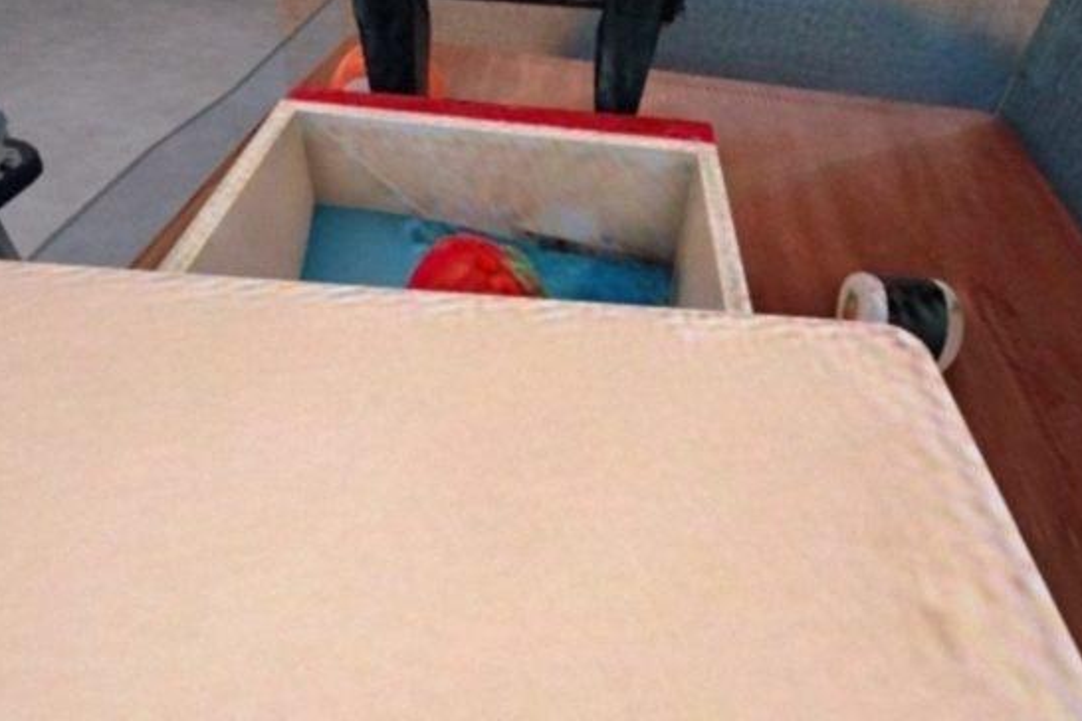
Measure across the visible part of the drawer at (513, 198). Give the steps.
Physical span ≈ 11.7 cm
Edge pixels: (224, 178), (731, 214)
Span in pixels = √((731 - 224)² + (214 - 178)²) = 508 px
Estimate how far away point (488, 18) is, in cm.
48.5
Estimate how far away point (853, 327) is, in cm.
11.5
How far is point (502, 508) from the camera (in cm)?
8.4
